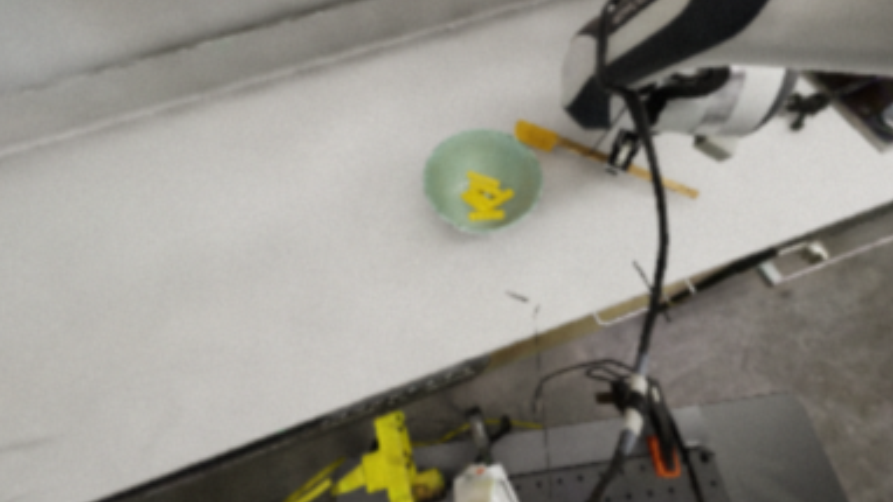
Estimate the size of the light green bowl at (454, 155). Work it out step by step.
Actual size ≈ 16.8 cm
Edge pixels: (423, 180), (541, 180)
Size in pixels = 541 - 423 = 118 px
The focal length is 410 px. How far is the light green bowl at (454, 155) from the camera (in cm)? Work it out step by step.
Depth = focal length × actual size / size in pixels = 410 × 16.8 / 118 = 58.4 cm
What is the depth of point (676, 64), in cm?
23.9
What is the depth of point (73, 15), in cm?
62.1
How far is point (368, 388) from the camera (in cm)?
54.0
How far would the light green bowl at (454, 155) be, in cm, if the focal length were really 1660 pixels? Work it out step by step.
Depth = focal length × actual size / size in pixels = 1660 × 16.8 / 118 = 236.3 cm
